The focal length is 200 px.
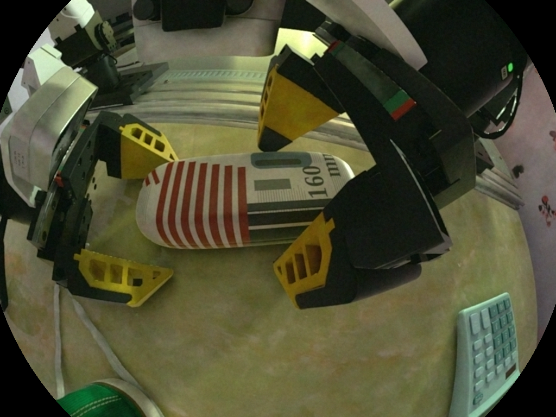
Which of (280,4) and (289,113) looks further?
(289,113)

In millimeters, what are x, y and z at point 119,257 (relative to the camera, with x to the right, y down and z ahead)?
(-126, 39, 124)

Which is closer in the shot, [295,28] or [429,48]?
[429,48]

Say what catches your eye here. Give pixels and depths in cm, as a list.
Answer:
- lace [102,342]: 8.6 cm

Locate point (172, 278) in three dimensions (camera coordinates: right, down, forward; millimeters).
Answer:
(-74, 49, 123)

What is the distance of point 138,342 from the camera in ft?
0.313

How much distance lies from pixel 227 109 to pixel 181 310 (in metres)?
0.222

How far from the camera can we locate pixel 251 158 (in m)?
0.127

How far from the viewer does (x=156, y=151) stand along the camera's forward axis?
0.447ft

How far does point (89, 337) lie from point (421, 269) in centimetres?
22.7

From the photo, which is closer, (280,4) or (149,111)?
(280,4)

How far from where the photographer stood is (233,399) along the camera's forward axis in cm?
8.6

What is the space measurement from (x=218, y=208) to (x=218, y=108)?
177mm

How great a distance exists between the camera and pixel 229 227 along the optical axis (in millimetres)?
107

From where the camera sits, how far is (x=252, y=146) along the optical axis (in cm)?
18.8

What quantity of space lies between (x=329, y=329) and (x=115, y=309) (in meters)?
0.156

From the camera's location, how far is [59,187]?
2.83 inches

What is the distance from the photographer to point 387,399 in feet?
0.278
